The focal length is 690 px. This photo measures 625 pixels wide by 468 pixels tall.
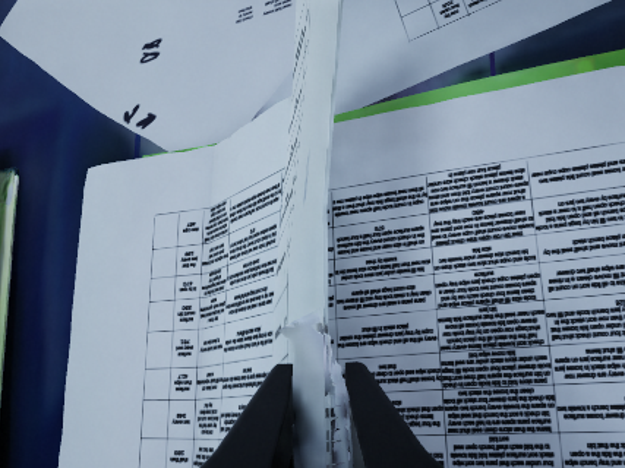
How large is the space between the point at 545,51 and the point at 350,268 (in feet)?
0.42

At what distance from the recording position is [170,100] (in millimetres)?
382

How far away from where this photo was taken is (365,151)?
324mm

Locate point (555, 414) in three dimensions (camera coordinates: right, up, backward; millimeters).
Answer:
(93, -69, -264)

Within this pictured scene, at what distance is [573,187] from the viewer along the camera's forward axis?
0.28 meters

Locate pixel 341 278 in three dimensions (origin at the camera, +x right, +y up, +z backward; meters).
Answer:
(0.013, -0.020, -0.313)

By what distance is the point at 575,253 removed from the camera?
0.906 ft

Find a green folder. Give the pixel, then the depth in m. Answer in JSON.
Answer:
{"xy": [498, 82], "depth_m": 0.308}

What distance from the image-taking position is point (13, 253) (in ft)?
1.31

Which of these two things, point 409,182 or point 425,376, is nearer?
point 425,376

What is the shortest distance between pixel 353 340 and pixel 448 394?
4.7cm

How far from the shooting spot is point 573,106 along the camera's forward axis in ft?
0.95

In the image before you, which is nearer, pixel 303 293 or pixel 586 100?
pixel 303 293

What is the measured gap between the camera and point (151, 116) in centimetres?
38.4

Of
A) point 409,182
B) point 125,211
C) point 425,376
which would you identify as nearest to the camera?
point 425,376

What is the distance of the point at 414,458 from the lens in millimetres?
78

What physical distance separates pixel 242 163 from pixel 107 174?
9.5cm

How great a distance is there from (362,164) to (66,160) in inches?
7.31
